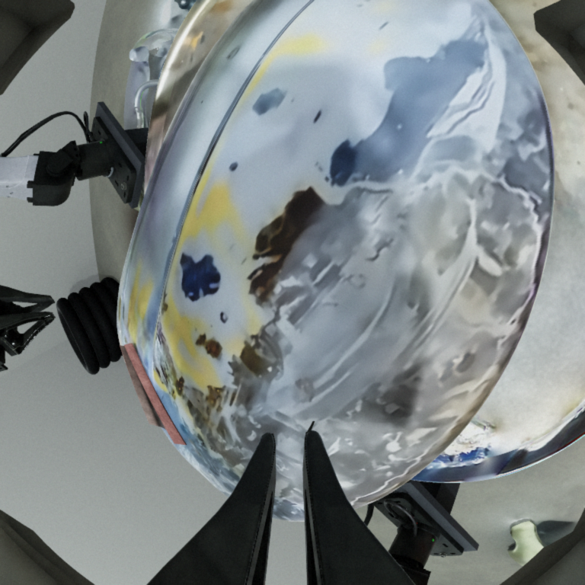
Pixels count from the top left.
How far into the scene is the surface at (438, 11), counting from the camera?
about 10.2 centimetres
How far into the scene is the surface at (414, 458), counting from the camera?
about 12.7 centimetres
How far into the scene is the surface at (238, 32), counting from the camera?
about 17.9 centimetres
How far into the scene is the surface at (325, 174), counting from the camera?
about 12.4 centimetres
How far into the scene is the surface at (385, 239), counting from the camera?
about 11.5 centimetres
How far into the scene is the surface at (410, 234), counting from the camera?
about 11.1 centimetres
